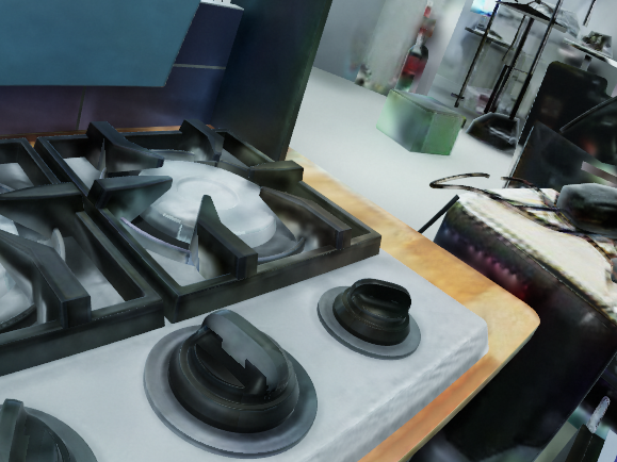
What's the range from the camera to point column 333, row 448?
~6.9 inches
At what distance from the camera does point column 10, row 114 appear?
~11.9 inches
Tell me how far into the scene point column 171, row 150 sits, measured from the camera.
~12.5 inches
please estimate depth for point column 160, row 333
~7.6 inches
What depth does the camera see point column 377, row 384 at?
~8.2 inches
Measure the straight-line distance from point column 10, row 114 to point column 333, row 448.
~10.5 inches
